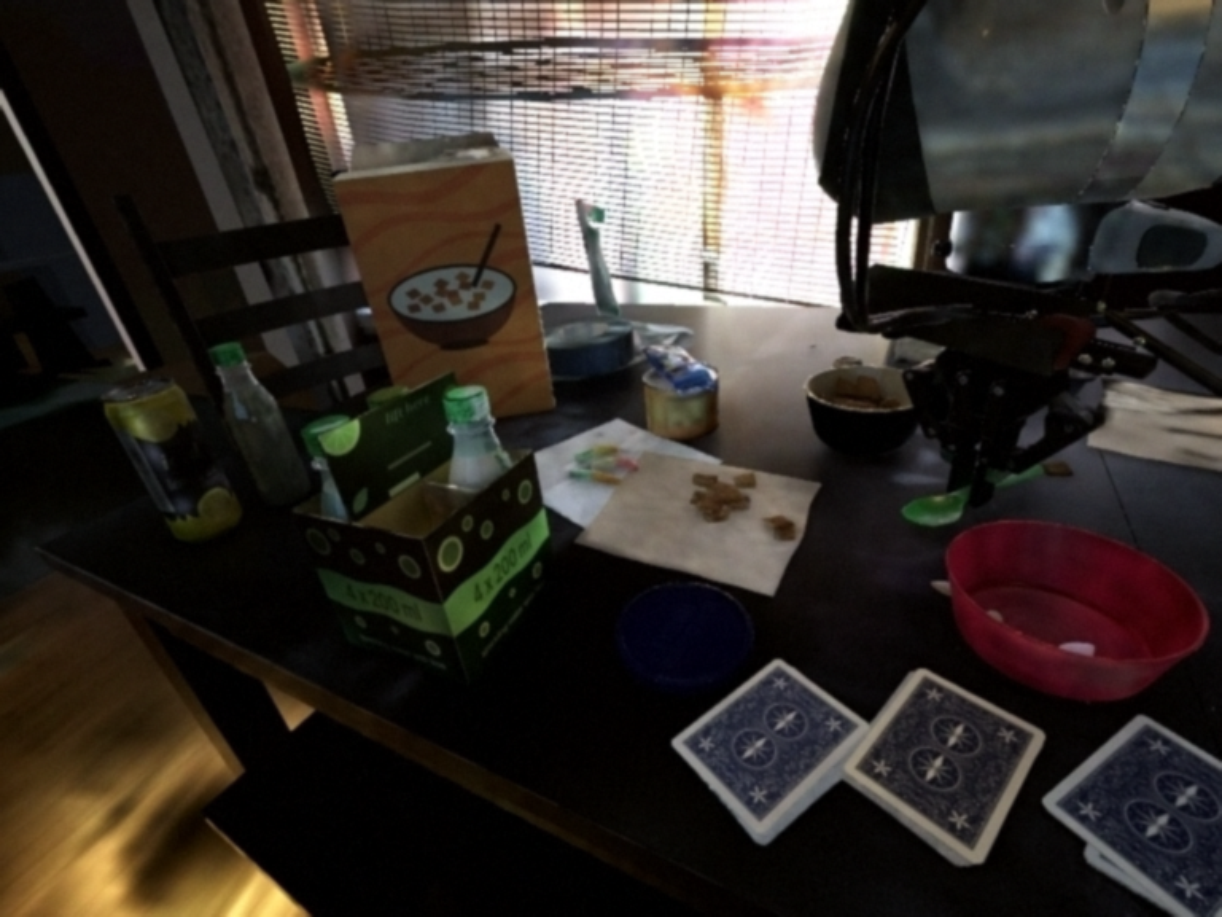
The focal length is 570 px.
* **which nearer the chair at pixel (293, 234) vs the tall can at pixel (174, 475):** the tall can
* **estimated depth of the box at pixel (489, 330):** 689 mm
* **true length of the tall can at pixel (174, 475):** 156 mm
